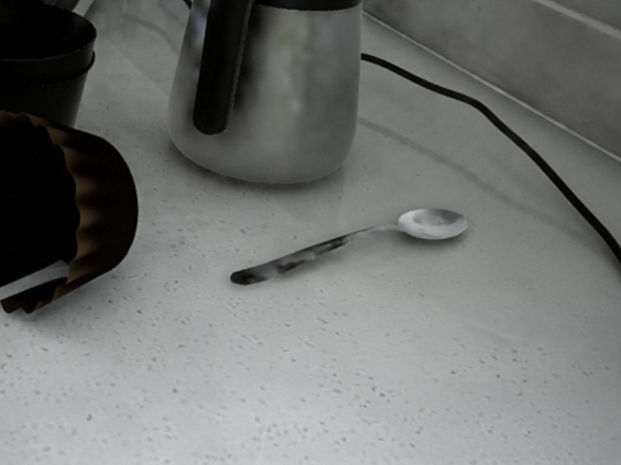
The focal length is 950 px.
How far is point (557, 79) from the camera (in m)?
0.927
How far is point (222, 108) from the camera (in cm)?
66.7
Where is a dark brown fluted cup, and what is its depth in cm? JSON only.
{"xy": [32, 197], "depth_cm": 62.0}
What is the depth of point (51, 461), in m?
0.459
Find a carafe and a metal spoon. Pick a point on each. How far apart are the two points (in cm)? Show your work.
Carafe: at (232, 115), depth ≈ 71.1 cm
Metal spoon: at (431, 227), depth ≈ 71.1 cm
Gap across the image ≈ 17.1 cm
Depth gap = 71.1 − 71.1 = 0.0 cm
Straight-line distance = √(gap across the image² + depth gap²) = √(17.1² + 0.0²) = 17.1 cm
